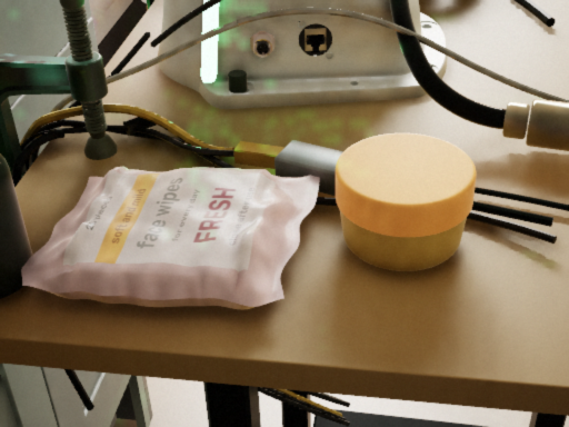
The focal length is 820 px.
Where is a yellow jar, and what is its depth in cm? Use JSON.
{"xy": [389, 258], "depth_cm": 41.4}
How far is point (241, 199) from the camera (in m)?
0.438
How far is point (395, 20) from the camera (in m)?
0.543
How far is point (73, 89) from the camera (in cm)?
49.6
